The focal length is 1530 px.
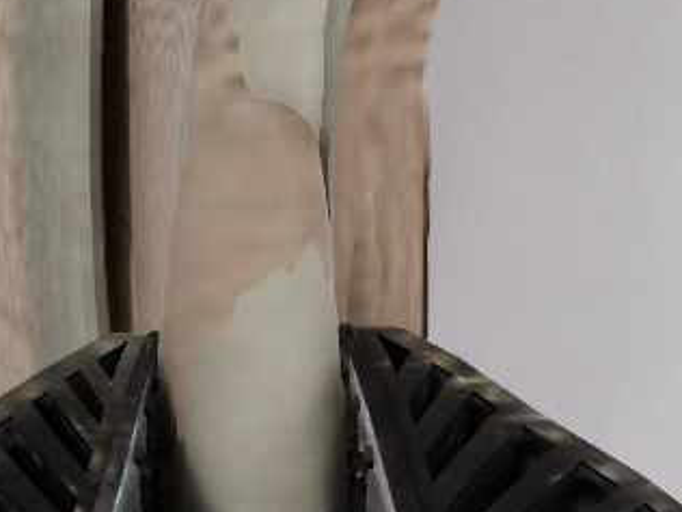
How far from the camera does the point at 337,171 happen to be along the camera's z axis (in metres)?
0.097

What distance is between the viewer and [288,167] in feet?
0.286

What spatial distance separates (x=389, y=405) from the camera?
80 millimetres

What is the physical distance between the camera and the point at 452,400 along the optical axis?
8.0 cm

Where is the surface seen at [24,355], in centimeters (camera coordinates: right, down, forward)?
(-3.3, 1.0, 16.0)

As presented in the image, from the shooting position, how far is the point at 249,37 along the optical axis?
94mm

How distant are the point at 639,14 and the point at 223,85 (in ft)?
0.572

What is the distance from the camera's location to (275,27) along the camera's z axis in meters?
0.094

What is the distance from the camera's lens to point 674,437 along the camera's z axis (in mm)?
271

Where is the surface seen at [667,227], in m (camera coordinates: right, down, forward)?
(0.055, -0.005, 0.263)

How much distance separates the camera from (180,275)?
0.276ft

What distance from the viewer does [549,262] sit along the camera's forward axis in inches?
10.37

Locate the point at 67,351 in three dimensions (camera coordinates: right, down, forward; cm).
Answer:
(-2.7, 0.9, 14.9)
